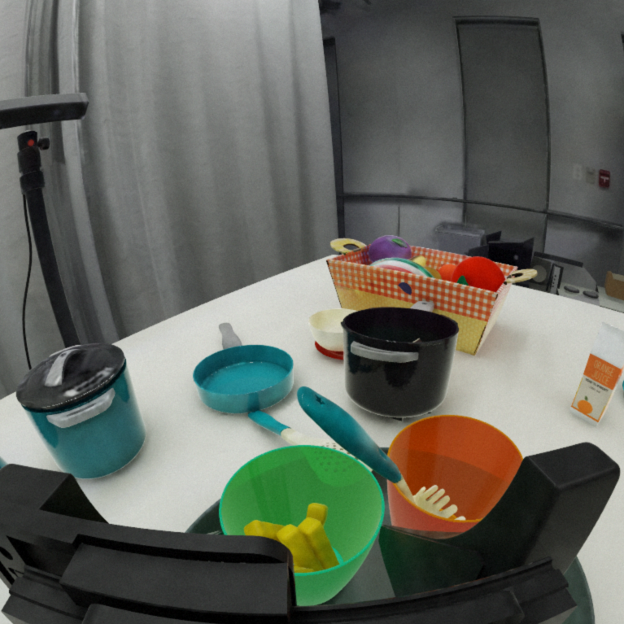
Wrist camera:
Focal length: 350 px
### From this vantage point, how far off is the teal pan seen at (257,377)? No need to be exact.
40 cm.

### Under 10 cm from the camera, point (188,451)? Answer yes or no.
No.

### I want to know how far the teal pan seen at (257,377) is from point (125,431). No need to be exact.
17 cm.

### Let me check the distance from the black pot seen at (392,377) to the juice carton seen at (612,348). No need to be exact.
24 cm.

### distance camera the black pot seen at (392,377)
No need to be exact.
29 cm.

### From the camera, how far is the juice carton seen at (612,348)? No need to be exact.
26 cm.

